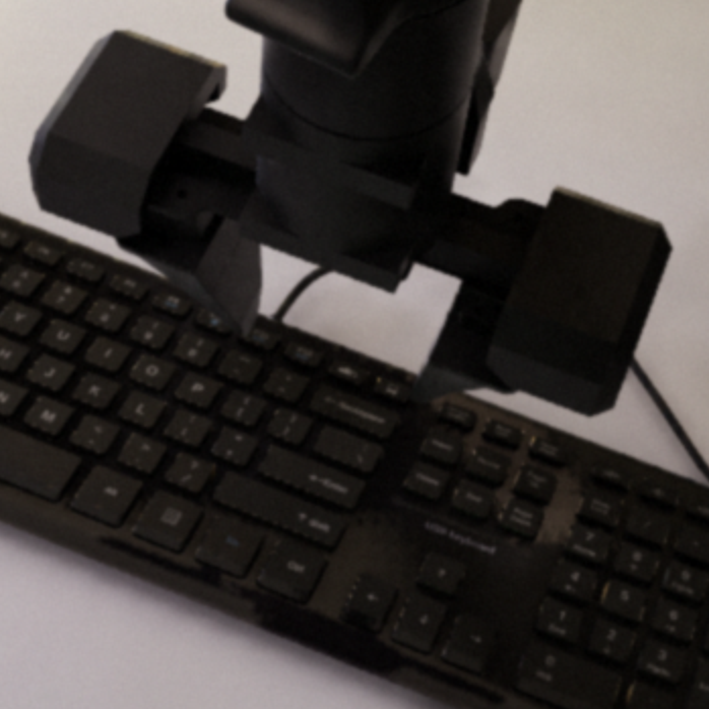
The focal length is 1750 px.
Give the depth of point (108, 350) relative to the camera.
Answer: About 67.3 cm
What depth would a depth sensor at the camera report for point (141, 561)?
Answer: About 61.5 cm
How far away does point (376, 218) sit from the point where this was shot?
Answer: About 47.6 cm
